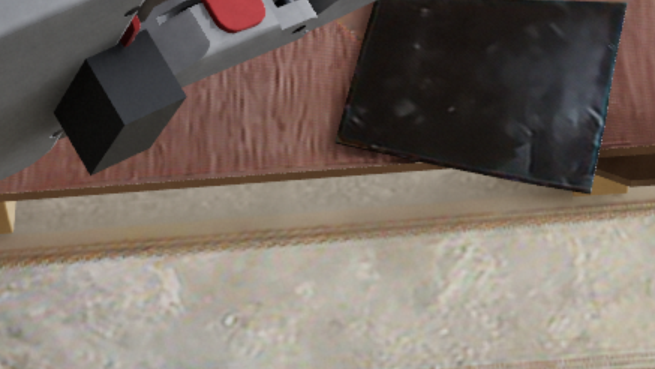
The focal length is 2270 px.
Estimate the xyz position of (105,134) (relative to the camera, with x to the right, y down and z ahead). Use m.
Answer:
(-0.066, -0.015, 0.671)

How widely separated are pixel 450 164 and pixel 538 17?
83 mm

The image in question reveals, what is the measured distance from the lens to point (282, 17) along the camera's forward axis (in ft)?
2.537

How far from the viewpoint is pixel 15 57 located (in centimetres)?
62.2

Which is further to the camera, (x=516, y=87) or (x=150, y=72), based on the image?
(x=516, y=87)

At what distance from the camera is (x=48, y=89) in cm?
66.9

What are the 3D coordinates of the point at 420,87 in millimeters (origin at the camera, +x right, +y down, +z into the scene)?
(36, -37, 881)

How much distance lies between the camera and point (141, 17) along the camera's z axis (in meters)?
0.662

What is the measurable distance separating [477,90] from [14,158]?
225 millimetres

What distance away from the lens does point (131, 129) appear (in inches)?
26.28

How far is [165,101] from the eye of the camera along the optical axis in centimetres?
66.5

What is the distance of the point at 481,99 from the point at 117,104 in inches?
9.73

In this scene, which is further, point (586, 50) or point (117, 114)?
point (586, 50)

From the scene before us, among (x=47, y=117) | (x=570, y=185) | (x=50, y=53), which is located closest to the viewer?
(x=50, y=53)

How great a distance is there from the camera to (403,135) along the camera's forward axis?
0.866 meters

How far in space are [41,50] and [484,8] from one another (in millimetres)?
313

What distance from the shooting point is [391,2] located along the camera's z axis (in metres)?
0.912
